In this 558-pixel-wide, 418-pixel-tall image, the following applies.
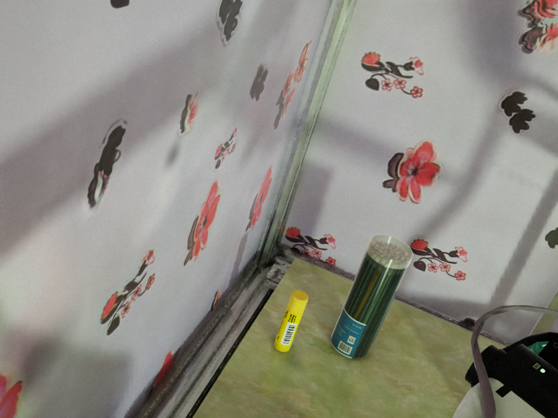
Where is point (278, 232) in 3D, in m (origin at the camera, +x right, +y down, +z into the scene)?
(-0.002, 0.046, 1.279)

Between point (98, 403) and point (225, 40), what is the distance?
0.424 meters

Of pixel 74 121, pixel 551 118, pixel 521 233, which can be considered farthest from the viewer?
pixel 521 233

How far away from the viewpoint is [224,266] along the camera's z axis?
3.491ft

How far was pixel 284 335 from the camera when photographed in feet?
3.266

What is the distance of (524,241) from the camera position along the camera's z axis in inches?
45.07

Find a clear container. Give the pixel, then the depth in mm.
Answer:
(364, 295), 988 mm

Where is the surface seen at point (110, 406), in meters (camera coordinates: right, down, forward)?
(-0.201, 0.236, 0.779)

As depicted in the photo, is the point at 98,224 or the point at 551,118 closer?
the point at 98,224

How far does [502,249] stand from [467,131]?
8.88 inches

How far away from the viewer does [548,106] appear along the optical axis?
1.049 meters

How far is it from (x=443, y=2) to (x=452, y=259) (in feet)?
1.492

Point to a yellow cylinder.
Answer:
(289, 318)

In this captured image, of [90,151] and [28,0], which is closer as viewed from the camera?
[28,0]

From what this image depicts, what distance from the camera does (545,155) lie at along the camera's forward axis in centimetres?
107.9

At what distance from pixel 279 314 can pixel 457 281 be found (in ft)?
1.164

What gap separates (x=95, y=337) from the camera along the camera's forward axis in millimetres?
650

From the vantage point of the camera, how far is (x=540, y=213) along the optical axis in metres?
1.118

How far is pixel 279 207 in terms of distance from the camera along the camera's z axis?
121.6cm
